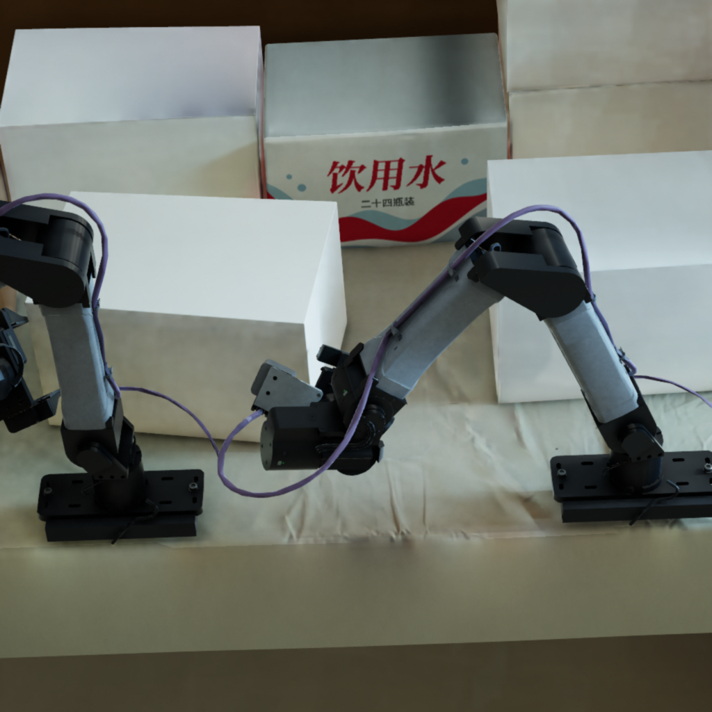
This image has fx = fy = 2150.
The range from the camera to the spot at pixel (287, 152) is 290 centimetres.
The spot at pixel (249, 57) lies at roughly 296 centimetres from the camera.
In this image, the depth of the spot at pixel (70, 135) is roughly 289 centimetres.
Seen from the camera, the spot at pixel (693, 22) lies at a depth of 283 centimetres.
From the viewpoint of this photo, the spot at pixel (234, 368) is 263 centimetres away.
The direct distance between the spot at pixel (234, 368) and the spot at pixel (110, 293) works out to 18 centimetres.
